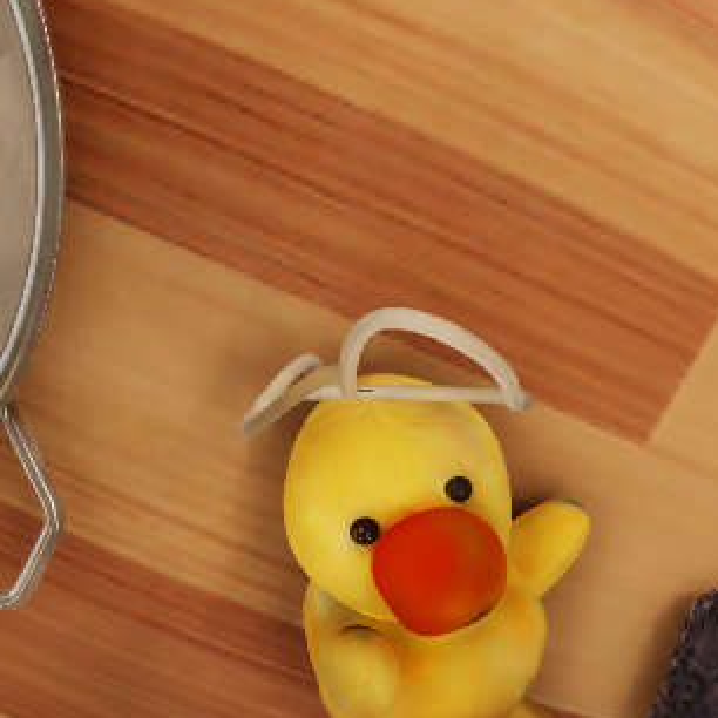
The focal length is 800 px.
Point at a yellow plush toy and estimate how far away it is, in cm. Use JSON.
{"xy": [376, 500], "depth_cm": 9.9}
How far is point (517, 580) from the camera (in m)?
0.12
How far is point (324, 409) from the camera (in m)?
0.11
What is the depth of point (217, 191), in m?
0.12
